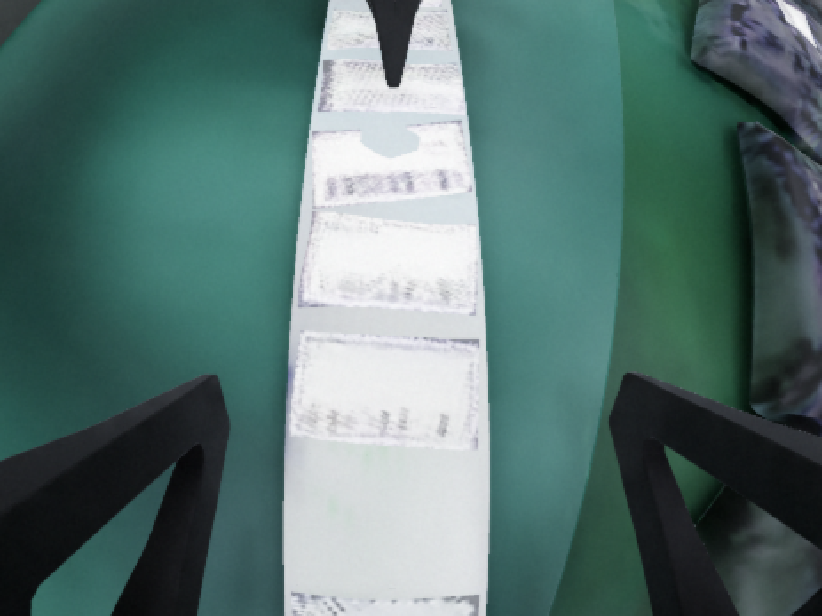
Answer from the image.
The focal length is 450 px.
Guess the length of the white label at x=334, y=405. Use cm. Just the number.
5.6
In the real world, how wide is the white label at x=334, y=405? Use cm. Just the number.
3.3
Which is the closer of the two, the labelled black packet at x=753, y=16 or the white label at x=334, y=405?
white label
